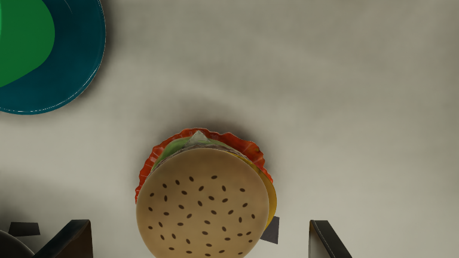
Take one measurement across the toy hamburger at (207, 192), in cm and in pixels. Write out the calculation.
Actual size ≈ 7.2 cm
Edge pixels: (135, 192), (275, 192)
Size in the image = 275 - 135 = 140 px
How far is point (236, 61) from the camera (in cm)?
21.7
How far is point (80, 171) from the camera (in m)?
0.228
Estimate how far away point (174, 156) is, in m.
0.181
